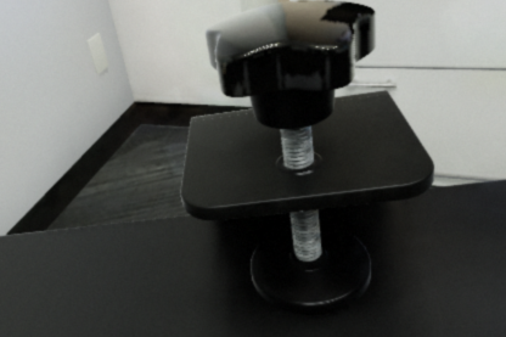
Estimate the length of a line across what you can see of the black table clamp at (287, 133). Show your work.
True size ~ 9.8 cm
Endpoints: (241, 12), (353, 302)
Size in the image = sqrt((353 - 241)**2 + (302 - 12)**2) = 311 px
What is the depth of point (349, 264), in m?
0.18
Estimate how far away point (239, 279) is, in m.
0.19
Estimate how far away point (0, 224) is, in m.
1.43
